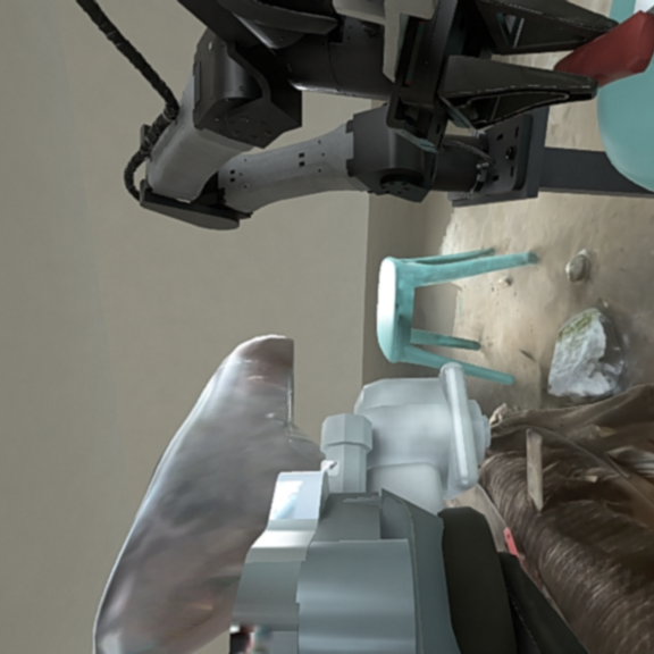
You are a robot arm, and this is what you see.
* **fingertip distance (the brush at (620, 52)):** 22 centimetres
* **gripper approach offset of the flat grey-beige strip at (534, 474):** 24 centimetres
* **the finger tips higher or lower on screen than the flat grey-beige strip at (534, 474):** lower
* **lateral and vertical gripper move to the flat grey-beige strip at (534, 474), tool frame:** 15 centimetres right, 20 centimetres down
